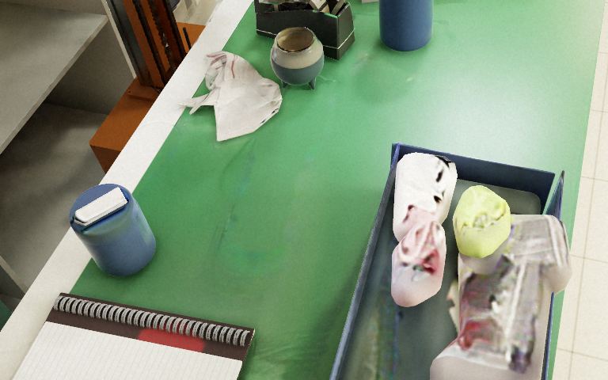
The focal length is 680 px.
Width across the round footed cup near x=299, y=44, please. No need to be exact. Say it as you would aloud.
eight centimetres
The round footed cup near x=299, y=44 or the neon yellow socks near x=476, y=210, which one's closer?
the neon yellow socks
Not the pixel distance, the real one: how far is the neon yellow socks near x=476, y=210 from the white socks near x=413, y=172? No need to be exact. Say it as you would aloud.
nine centimetres
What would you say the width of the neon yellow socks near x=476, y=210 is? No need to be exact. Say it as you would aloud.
six centimetres
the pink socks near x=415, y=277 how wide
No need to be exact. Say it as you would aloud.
five centimetres
